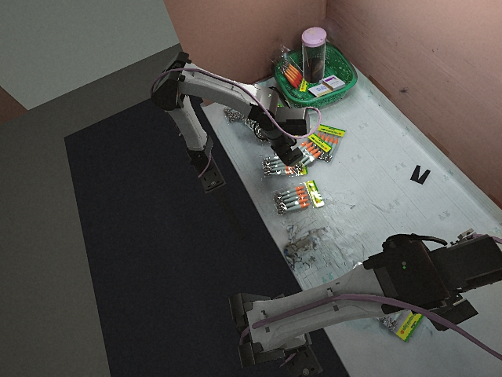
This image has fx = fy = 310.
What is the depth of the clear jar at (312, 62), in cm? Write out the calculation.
Physical size ≈ 8.2 cm
Edges: (302, 62), (324, 62)
Size in pixels = 324 − 302 = 22 px
Distance = focal length × physical size / size in pixels = 310 × 8.2 / 22 = 115.5 cm
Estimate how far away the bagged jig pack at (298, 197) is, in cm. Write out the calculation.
Physical size ≈ 16.2 cm
Edges: (272, 205), (319, 192)
Size in pixels = √((319 − 272)² + (205 − 192)²) = 49 px
Distance = focal length × physical size / size in pixels = 310 × 16.2 / 49 = 102.5 cm
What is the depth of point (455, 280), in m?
0.37
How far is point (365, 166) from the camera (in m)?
1.04
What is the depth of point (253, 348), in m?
0.40
